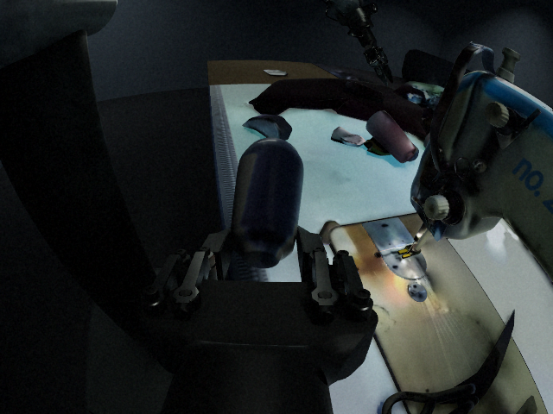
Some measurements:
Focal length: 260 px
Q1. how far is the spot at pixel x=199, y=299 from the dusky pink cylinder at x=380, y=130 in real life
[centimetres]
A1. 47.6

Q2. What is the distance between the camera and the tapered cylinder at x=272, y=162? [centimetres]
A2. 19.6

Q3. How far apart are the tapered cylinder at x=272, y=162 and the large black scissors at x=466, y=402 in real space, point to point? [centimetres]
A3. 29.0

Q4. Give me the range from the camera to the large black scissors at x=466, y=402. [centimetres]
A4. 14.2

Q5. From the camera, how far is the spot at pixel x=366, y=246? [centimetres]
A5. 29.8

